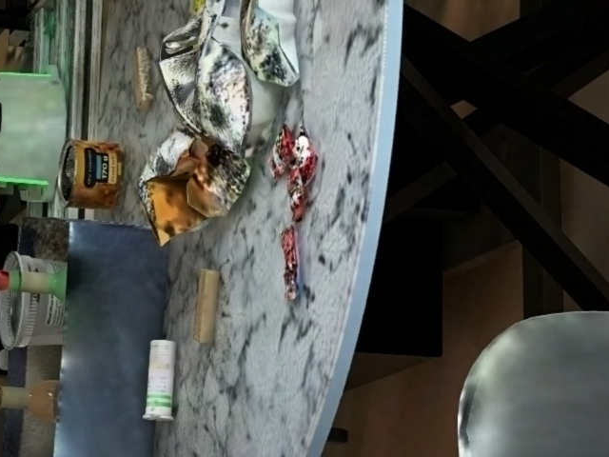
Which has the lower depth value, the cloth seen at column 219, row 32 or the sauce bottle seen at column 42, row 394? cloth
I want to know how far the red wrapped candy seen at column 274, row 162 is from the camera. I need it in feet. 8.4
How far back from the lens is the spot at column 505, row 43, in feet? 9.5
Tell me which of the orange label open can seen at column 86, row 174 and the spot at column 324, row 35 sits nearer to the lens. spot at column 324, row 35
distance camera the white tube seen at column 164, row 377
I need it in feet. 9.3
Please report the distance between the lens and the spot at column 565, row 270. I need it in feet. 9.7
